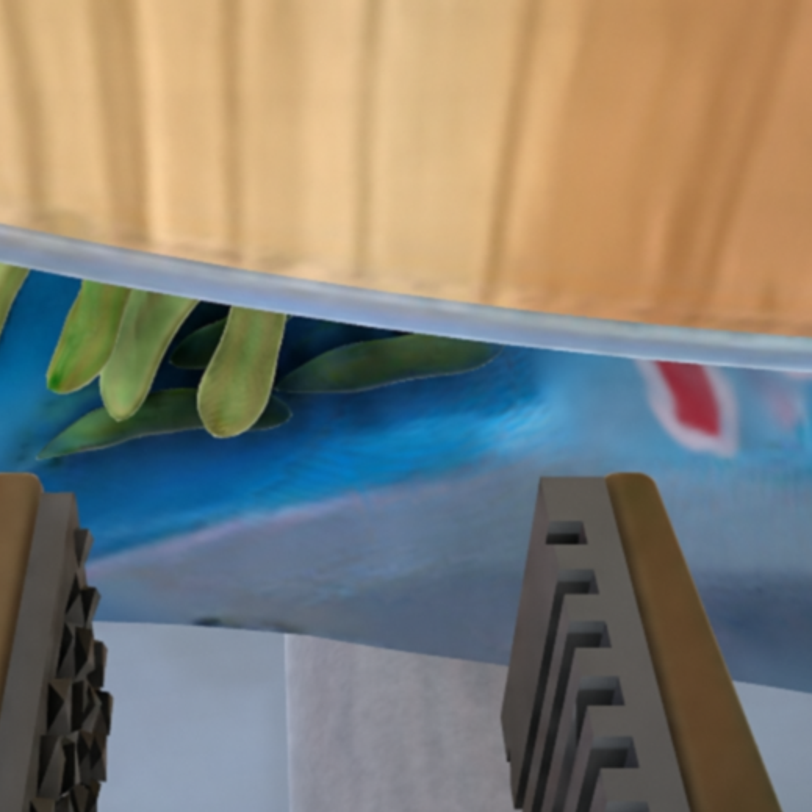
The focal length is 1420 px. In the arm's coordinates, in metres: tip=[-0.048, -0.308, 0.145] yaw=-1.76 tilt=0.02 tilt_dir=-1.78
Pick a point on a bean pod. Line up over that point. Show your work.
Bean pod: pixel (85, 337)
Going straight down, the gripper lands at: (293, 153)
Error right in the picture ≈ -0.034 m
Error up in the picture ≈ -0.081 m
Picture right, in the arm's axes = (cos(yaw), sin(yaw)) = (cos(-1.76), sin(-1.76)) = (-0.188, -0.982)
Picture up, in the arm's axes = (-sin(yaw), cos(yaw)) = (0.982, -0.188)
Move = error right · picture right + error up · picture up = -0.034 · (-0.188, -0.982) + (-0.081) · (0.982, -0.188) = (-0.073, 0.049) m
New position = tip + move = (-0.048, -0.308) + (-0.073, 0.049) = (-0.121, -0.259) m
Length of the move = √((-0.073)² + 0.049²) = 0.088 m
Lined up before the move (within 0.02 m)? 0.088 ≥ 0.02, so no
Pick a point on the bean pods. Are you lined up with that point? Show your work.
Bean pods: pixel (404, 355)
Going straight down, the gripper lands at: (293, 153)
Error right in the picture ≈ 0.025 m
Error up in the picture ≈ -0.100 m
Picture right, in the arm's axes = (cos(yaw), sin(yaw)) = (cos(-1.76), sin(-1.76)) = (-0.188, -0.982)
Picture up, in the arm's axes = (-sin(yaw), cos(yaw)) = (0.982, -0.188)
Move = error right · picture right + error up · picture up = 0.025 · (-0.188, -0.982) + (-0.100) · (0.982, -0.188) = (-0.103, -0.006) m
New position = tip + move = (-0.048, -0.308) + (-0.103, -0.006) = (-0.151, -0.314) m
Length of the move = √((-0.103)² + (-0.006)²) = 0.103 m
Lined up (within 0.02 m)? 0.103 ≥ 0.02, so no
